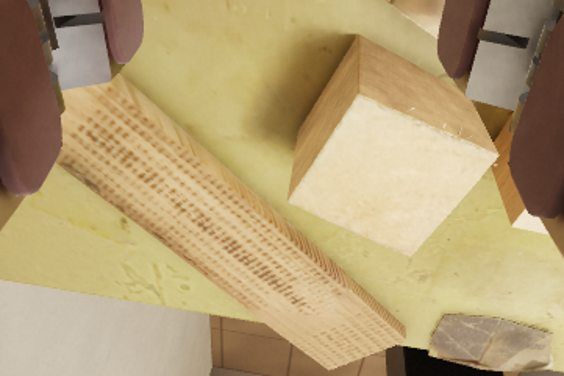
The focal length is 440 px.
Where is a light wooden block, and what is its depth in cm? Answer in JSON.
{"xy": [400, 175], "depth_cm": 22.0}
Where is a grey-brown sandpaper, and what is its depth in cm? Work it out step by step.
Pixel: (513, 347)
Edges: (431, 336), (549, 349)
Size in the image = sqrt((549 - 431)**2 + (349 - 336)**2) = 119 px
True size ~ 10.3 cm
Distance from the camera = focal length * true size / size in the image = 440 * 10.3 / 119 = 38.1 cm
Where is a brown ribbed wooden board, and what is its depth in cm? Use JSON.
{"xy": [241, 261], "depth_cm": 36.5}
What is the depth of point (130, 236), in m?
0.391
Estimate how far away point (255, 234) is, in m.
0.346
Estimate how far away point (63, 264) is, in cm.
42.9
